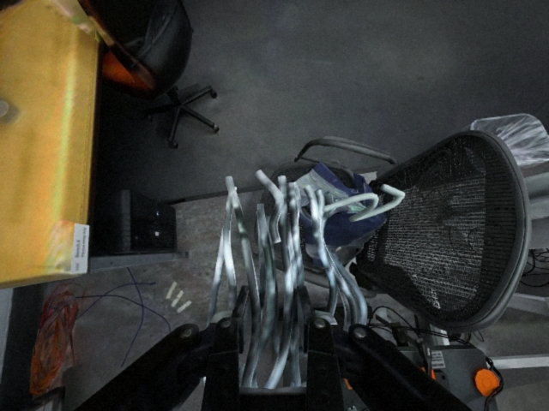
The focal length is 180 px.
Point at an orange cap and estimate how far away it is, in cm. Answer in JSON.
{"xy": [479, 378], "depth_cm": 50.4}
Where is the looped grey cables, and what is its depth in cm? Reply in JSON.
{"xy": [286, 352], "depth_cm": 12.4}
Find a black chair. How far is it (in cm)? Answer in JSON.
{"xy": [504, 211], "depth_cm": 42.4}
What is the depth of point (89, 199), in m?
0.630
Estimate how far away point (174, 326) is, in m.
1.196
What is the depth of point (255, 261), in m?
1.291
